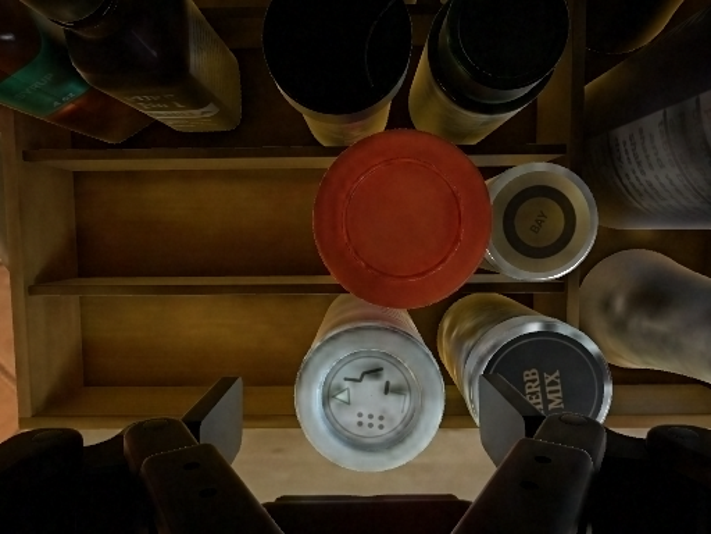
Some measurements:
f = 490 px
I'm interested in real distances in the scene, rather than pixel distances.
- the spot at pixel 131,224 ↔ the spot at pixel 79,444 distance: 19.6 centimetres
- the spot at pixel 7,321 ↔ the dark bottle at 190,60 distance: 131.5 centimetres
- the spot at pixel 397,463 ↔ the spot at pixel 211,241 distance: 16.3 centimetres
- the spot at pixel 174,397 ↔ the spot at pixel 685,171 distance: 24.7 centimetres
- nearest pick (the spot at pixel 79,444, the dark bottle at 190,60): the spot at pixel 79,444
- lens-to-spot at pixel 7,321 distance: 120.7 centimetres
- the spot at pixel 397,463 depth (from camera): 15.9 centimetres
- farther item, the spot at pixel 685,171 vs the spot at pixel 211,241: the spot at pixel 211,241
